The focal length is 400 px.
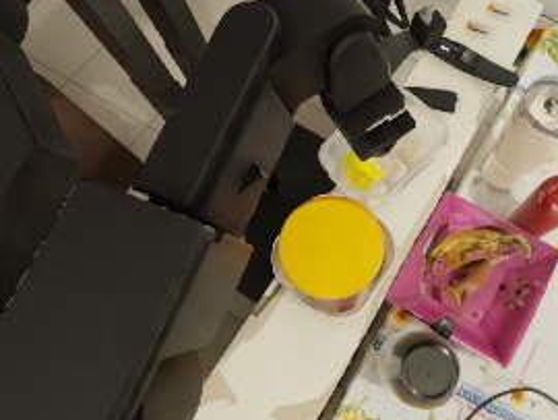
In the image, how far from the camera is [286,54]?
0.279 m

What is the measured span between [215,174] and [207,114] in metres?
0.039

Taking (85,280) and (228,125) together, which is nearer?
(85,280)

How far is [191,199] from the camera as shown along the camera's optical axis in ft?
0.856

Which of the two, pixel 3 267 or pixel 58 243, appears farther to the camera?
pixel 3 267

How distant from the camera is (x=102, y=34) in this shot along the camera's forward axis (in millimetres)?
677

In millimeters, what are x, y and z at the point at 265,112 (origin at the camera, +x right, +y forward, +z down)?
(-3, 285, -67)

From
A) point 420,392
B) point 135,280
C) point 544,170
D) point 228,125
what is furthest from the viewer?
point 544,170

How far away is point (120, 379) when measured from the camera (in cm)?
22.4

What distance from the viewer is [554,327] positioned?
2.169 feet

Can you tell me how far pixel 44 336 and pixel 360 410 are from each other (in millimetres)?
607

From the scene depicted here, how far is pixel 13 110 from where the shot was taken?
0.319 m

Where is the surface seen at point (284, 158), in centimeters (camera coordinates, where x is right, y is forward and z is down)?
(4.8, 146.0, -18.6)

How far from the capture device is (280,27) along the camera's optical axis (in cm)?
28.1

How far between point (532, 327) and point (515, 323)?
77 mm

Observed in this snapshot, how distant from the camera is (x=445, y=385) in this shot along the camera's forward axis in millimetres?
453

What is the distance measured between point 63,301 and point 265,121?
0.158 meters

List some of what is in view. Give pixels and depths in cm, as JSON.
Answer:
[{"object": "red bottle", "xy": [548, 193], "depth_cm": 55.5}]
